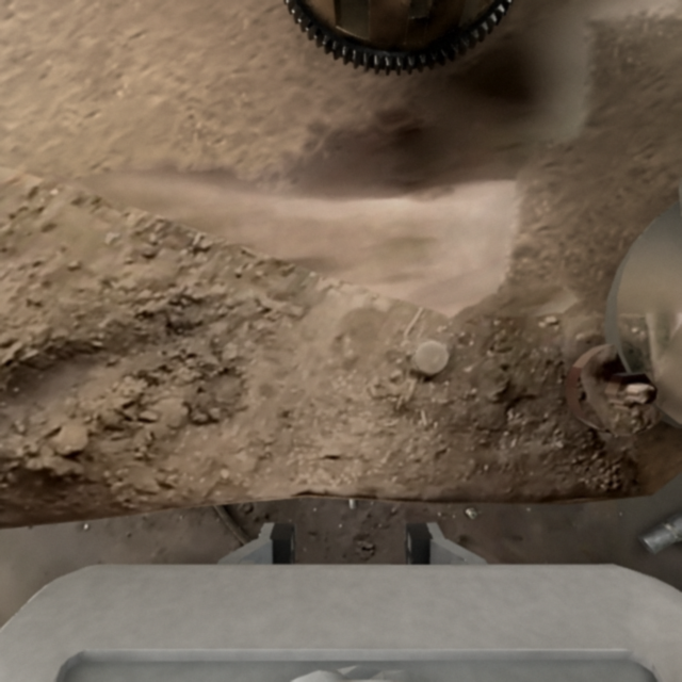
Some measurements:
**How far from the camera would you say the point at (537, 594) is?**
12.3 cm

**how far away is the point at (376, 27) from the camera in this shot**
16.8 cm

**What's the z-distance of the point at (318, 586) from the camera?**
12.6 cm

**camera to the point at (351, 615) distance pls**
11.4 cm

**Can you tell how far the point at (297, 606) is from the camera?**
11.8 cm

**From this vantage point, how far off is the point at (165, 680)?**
9.7 cm

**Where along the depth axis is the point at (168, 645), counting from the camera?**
10.4 cm

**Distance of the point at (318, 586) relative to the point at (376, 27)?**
21.3 cm

